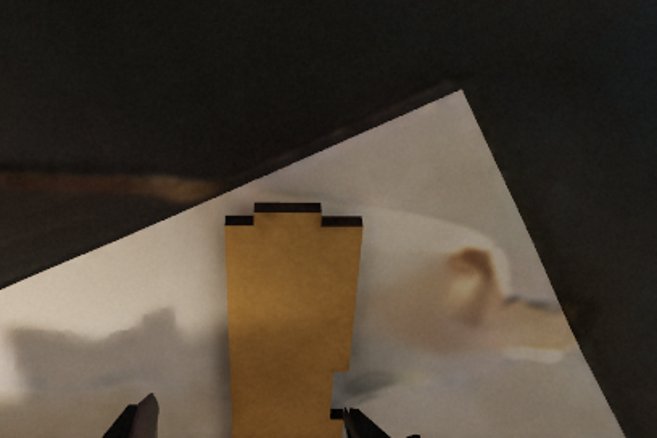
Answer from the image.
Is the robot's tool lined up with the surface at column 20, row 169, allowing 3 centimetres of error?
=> no
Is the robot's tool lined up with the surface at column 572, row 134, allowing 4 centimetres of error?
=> no
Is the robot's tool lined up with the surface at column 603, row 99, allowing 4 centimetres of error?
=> no
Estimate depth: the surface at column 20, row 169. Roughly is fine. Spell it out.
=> twelve centimetres
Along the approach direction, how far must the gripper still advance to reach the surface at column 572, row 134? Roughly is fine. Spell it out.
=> two centimetres
